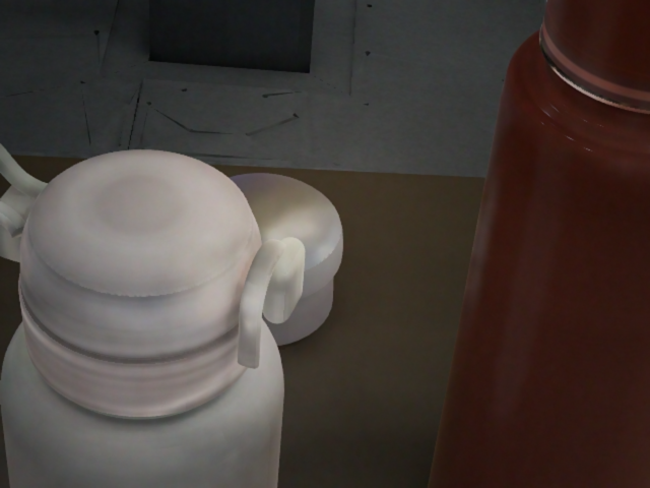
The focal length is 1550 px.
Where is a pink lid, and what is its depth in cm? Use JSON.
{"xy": [98, 277], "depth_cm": 39.1}
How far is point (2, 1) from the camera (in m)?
1.212
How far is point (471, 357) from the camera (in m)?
0.526
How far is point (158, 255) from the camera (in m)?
0.394
